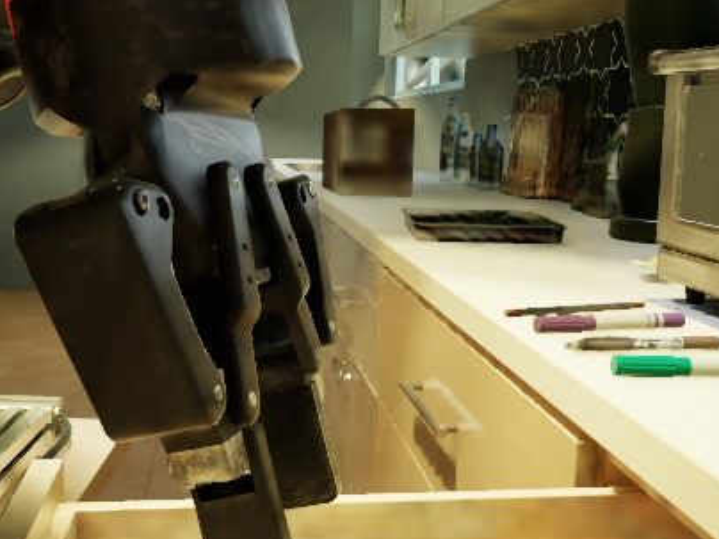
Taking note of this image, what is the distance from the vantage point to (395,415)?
1293mm

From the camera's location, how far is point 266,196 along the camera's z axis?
0.258m

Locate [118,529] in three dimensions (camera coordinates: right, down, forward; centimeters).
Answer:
(-15.2, 16.3, 56.5)

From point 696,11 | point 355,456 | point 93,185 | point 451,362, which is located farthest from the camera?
point 355,456

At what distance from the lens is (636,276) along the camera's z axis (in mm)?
1118

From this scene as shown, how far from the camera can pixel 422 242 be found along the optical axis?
1402 mm

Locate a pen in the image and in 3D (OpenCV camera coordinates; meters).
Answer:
(687, 344), at (0.262, 0.060, 0.729)

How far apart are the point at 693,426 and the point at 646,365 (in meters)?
0.106

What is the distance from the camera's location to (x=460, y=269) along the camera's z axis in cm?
113.8

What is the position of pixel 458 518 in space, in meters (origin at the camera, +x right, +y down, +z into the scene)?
(0.065, 0.165, 0.598)

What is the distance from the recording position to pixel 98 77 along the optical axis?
0.711 ft

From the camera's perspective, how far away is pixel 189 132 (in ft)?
0.760

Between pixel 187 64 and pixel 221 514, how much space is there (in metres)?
0.113

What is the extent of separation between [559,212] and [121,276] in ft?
6.222

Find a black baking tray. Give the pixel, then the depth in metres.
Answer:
[440, 217], 1.691 metres

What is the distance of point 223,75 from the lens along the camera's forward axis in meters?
0.226

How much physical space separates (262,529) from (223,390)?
4.3 centimetres

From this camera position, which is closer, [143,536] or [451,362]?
[143,536]

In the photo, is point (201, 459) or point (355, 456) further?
point (355, 456)

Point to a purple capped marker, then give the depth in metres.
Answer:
[566,326], 0.782 metres
